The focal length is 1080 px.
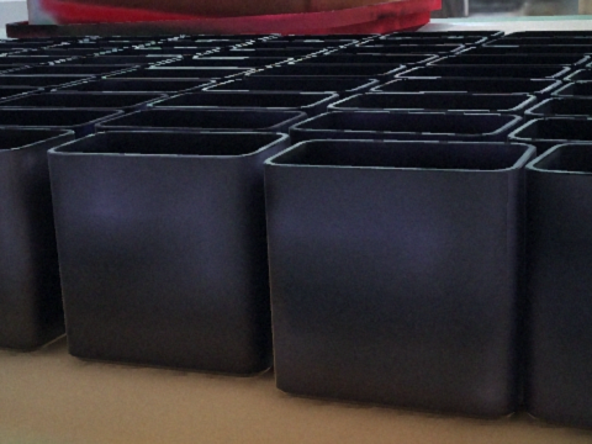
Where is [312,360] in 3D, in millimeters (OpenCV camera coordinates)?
(4, 30, 232)

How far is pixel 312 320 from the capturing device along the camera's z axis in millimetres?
229

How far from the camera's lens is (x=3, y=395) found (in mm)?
246

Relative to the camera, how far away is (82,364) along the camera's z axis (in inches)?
10.33

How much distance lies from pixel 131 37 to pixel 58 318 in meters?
0.333

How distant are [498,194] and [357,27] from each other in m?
0.912

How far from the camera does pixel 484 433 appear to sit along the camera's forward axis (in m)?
0.217

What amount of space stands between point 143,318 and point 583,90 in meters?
0.151

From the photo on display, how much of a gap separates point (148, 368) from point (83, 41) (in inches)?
13.66

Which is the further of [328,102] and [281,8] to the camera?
[281,8]

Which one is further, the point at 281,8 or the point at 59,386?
the point at 281,8

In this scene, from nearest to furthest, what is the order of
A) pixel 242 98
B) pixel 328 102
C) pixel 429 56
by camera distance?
pixel 328 102
pixel 242 98
pixel 429 56

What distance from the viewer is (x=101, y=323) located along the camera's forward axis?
0.257 meters

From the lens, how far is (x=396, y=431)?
220 millimetres

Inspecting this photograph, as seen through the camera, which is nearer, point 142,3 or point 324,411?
point 324,411

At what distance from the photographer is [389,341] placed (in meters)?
0.224

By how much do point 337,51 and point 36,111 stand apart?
0.165 meters

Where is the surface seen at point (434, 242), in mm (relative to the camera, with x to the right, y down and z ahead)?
(27, 4, 215)

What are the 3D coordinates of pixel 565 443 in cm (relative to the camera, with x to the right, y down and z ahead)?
(5.2, 4.3, 21.2)

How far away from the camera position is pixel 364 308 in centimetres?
22.5

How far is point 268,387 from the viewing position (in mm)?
244

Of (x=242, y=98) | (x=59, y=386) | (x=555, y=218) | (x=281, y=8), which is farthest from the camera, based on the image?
(x=281, y=8)

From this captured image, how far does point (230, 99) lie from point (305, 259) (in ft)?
0.404
